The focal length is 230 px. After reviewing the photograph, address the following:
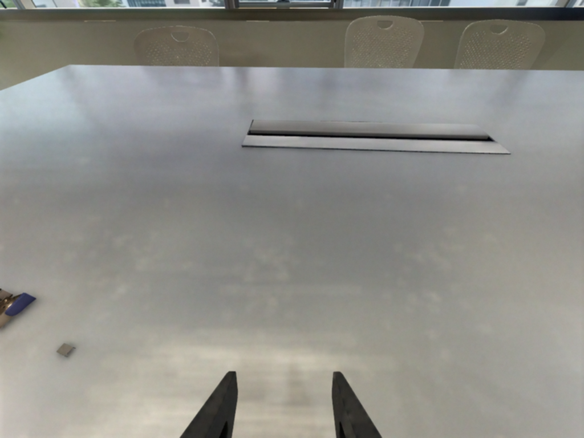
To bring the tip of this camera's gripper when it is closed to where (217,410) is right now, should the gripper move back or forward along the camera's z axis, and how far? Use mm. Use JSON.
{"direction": "back", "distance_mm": 24}

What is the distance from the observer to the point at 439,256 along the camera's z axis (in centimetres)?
31.9

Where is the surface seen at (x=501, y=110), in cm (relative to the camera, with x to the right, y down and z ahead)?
(61.0, -31.6, 66.0)

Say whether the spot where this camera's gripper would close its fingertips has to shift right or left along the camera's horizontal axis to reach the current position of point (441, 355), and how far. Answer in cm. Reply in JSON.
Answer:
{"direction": "right", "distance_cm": 15.9}

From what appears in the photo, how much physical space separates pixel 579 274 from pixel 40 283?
0.702 m

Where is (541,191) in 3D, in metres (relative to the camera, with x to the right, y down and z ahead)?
(0.454, -0.049, 0.413)

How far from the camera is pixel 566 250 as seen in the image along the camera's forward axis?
325 millimetres

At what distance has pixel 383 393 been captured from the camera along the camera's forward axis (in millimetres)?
215

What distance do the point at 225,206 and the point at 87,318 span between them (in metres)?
0.222

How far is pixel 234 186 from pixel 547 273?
481 mm

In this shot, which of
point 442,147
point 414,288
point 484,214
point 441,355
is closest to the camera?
point 441,355

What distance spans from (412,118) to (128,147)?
725 mm

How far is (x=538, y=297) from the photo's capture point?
27.8 centimetres

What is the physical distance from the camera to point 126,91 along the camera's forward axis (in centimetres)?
77.0

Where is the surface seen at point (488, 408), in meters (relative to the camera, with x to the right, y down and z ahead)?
(0.179, 0.173, 0.207)

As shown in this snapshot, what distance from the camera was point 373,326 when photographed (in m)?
0.255

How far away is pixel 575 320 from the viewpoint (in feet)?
0.850

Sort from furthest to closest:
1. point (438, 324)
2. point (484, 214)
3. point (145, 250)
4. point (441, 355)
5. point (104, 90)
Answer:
1. point (104, 90)
2. point (484, 214)
3. point (145, 250)
4. point (438, 324)
5. point (441, 355)

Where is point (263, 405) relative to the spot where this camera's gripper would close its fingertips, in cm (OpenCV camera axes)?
(-2.3, 10.4, 11.4)

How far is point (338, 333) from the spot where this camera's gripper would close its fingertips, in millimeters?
175

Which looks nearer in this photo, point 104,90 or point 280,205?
point 280,205

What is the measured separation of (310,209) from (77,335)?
331 mm

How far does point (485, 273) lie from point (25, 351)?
544mm

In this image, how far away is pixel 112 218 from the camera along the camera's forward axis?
0.368 metres

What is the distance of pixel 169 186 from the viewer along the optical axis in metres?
0.425

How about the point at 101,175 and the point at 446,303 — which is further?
the point at 101,175

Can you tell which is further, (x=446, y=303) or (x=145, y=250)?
(x=145, y=250)
